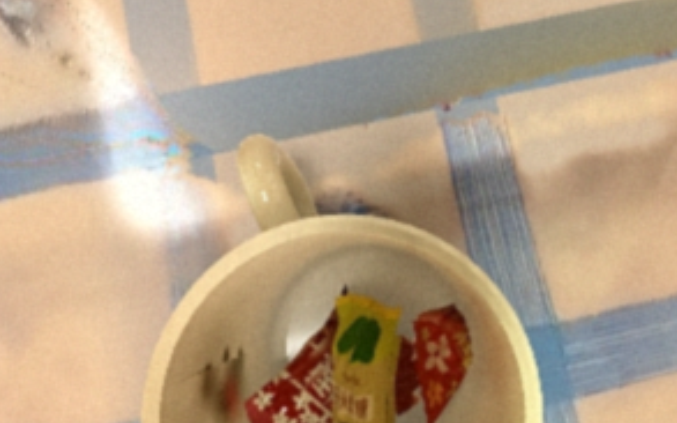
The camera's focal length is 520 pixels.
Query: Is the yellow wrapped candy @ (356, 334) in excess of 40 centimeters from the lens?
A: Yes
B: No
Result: B
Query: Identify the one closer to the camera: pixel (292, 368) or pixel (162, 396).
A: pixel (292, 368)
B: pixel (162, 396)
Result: B
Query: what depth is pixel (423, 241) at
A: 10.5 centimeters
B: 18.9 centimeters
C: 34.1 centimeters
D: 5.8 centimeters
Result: A
